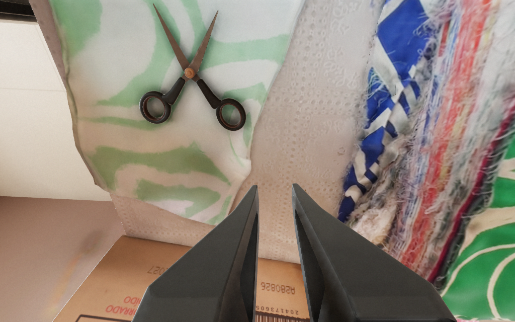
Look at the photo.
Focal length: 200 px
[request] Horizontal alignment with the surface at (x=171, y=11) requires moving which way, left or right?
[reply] Easy: left.
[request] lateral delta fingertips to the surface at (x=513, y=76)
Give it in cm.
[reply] 15.3 cm to the right, roughly.
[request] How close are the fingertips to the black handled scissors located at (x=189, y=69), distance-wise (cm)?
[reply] Looks like 15.4 cm.
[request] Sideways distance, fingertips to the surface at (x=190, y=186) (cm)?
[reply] 11.1 cm to the left or so.
